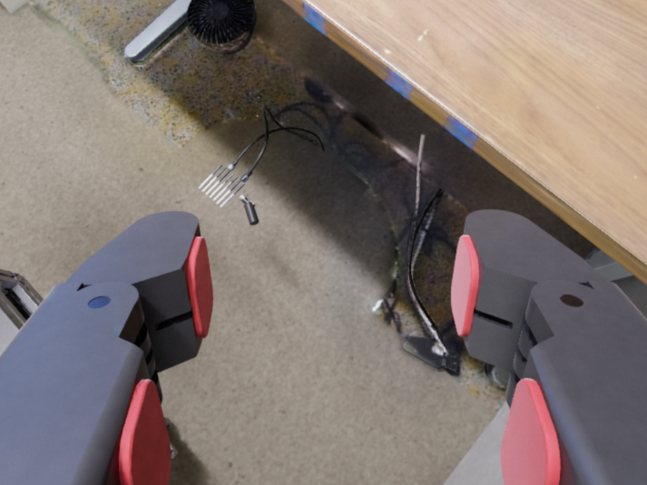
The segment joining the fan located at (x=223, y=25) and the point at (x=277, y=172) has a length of 1.6 feet.
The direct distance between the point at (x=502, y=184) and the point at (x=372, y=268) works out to 1.5 feet.
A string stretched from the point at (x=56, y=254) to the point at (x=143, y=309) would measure 4.2 feet.
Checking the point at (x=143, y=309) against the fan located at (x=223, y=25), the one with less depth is the point at (x=143, y=309).
